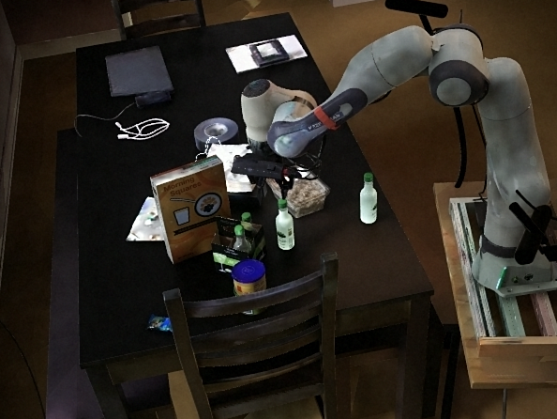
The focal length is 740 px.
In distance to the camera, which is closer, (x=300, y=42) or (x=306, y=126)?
(x=306, y=126)

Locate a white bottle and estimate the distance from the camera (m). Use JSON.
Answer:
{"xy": [367, 210], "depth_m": 2.172}

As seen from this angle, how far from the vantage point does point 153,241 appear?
2.213 m

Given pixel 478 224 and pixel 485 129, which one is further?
pixel 478 224

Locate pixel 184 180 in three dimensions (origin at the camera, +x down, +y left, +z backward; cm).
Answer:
(-7.7, 25.3, -198.0)

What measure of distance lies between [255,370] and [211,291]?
304 millimetres

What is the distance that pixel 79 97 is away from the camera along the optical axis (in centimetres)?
289.3

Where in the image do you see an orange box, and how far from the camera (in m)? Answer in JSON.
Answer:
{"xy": [192, 214], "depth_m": 2.062}

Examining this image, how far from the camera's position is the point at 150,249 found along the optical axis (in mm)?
2189

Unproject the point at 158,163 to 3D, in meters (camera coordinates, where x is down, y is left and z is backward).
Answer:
(-0.155, 0.411, -2.515)

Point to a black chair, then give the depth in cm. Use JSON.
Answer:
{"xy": [252, 379], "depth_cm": 200.1}

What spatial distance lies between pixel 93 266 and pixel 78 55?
1.336 m

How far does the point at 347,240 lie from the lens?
2.155 meters

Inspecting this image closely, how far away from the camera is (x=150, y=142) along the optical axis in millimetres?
2618

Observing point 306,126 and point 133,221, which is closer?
point 306,126

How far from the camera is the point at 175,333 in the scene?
1.745 meters

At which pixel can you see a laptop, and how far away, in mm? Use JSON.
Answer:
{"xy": [129, 66], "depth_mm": 3016}

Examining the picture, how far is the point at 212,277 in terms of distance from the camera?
208.0cm

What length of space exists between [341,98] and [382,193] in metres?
0.752

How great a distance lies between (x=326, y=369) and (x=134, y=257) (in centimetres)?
64.5

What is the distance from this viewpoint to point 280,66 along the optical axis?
2.958 meters
